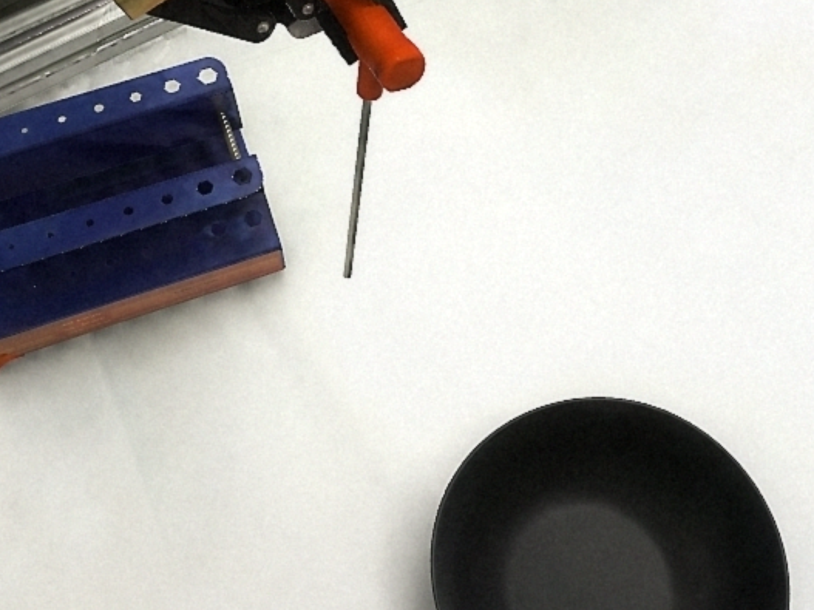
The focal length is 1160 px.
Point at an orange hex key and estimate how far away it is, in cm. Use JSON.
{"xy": [397, 70], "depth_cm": 45.3}
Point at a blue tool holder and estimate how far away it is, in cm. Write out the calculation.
Location: (125, 179)
Endpoints: (48, 103), (121, 322)
Size in the image = sqrt((121 - 48)^2 + (322 - 103)^2) = 231 px
Actual size: about 13.4 cm
Depth = focal length * actual size / size in the image = 1160 * 13.4 / 231 = 67.3 cm
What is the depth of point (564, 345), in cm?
68.4
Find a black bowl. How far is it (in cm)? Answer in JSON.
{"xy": [589, 564], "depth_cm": 62.3}
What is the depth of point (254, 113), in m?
0.756
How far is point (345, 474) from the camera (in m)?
0.649
